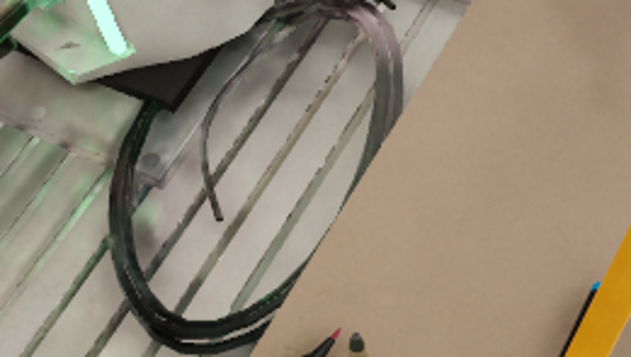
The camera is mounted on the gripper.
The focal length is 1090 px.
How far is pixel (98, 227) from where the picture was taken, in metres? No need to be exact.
0.57 metres.
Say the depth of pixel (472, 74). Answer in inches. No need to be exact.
16 inches.
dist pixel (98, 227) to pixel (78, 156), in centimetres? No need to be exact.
5 centimetres.
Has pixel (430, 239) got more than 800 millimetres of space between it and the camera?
No.
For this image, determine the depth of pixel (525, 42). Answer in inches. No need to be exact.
17 inches.
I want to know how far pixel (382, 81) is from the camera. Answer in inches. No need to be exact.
23 inches.
